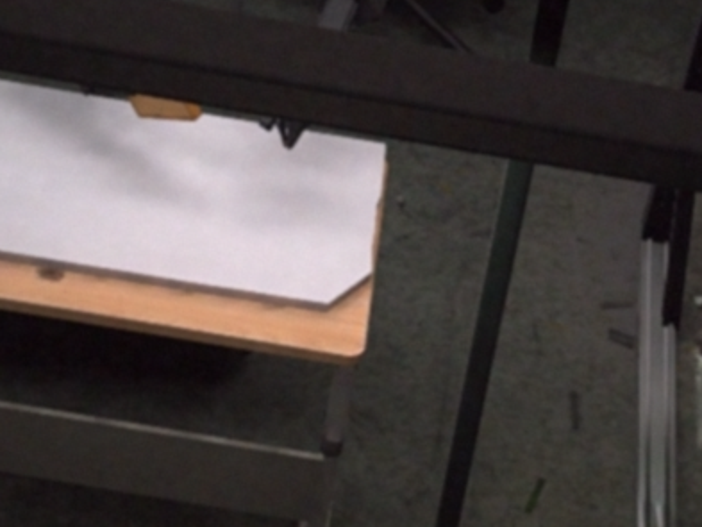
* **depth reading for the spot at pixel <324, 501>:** 4.39 m.
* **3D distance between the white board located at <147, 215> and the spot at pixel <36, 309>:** 0.31 m.
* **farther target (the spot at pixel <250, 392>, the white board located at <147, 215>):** The spot at pixel <250, 392>.
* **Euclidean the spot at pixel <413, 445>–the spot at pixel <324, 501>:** 0.67 m.
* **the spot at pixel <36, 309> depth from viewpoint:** 4.12 m.
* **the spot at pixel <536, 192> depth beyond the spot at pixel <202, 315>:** 1.65 m.
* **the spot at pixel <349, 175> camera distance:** 4.50 m.
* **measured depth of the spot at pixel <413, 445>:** 5.03 m.
